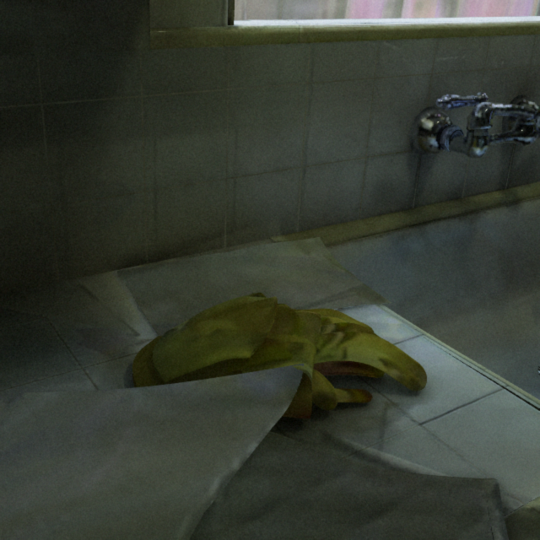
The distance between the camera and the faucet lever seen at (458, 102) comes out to 91.9 cm.
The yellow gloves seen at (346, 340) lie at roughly 62.2 cm from the camera.
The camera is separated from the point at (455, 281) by 112.7 cm.
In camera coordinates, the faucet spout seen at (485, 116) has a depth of 89.3 cm.
